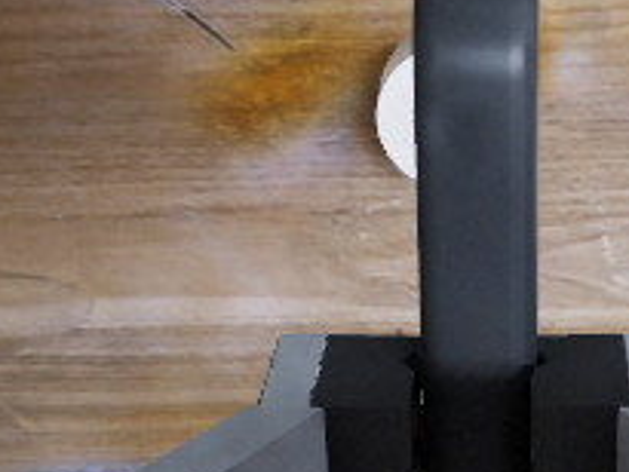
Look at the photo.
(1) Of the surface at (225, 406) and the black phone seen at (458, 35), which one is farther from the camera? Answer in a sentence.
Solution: The surface at (225, 406) is the more distant one.
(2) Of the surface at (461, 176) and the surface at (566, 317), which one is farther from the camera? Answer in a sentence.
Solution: The surface at (566, 317) is the more distant one.
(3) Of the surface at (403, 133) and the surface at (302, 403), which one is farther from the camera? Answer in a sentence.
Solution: The surface at (403, 133) is the more distant one.
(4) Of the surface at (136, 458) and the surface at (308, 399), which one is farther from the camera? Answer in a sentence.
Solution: The surface at (136, 458) is the more distant one.
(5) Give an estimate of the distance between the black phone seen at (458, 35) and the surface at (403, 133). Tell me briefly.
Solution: roughly 38.2 centimeters
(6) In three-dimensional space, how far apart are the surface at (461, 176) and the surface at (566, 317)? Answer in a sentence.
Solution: The distance is about 43.9 centimeters.
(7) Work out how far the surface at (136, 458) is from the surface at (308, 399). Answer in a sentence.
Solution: I'd say 47.9 centimeters.
